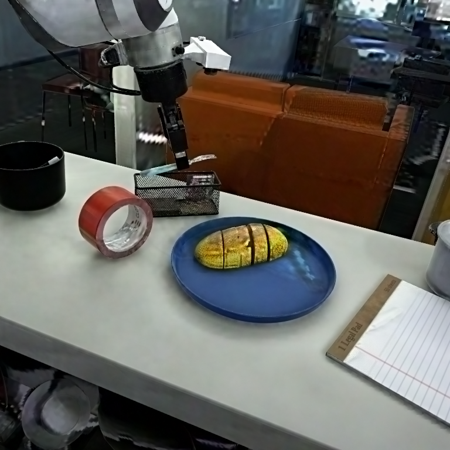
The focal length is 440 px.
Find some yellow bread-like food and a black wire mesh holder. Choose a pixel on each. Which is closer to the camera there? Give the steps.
Yellow bread-like food: at (218, 248), depth ≈ 66.3 cm
Black wire mesh holder: at (218, 184), depth ≈ 77.7 cm
Compare the depths: 66.3 < 77.7
Closer: yellow bread-like food
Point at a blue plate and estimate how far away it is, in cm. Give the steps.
Location: (260, 295)
Edge pixels: (171, 255), (334, 284)
Size in the image = sqrt((334 - 171)^2 + (284 - 255)^2) = 166 px
True size ≈ 24.7 cm
Depth = focal length * true size / size in the image = 440 * 24.7 / 166 = 65.5 cm
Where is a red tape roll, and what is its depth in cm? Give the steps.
Location: (90, 220)
Edge pixels: (87, 199), (143, 243)
Size in the image = sqrt((143 - 87)^2 + (243 - 199)^2) = 71 px
True size ≈ 10.9 cm
Depth = focal length * true size / size in the image = 440 * 10.9 / 71 = 67.5 cm
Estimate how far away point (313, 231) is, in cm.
79.1
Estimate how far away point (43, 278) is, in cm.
61.7
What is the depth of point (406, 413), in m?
0.478
